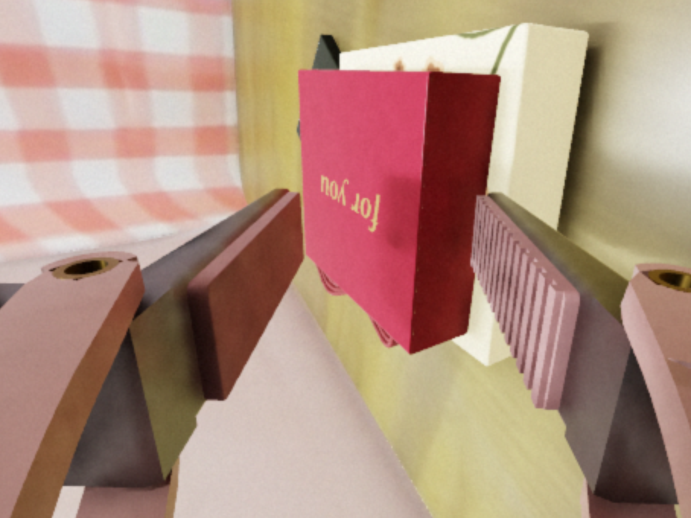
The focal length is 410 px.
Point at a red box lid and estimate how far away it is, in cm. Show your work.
Position in the image: (372, 192)
Edge pixels: (395, 345), (399, 70)
Apparent span = √((399 − 395)² + (345 − 70)²) = 275 px
Actual span ≈ 8.2 cm
Depth = focal length × actual span ÷ apparent span = 410 × 8.2 ÷ 275 = 12.2 cm
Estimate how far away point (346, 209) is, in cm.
14.6
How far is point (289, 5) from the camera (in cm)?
29.9
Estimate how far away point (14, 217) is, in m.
0.418
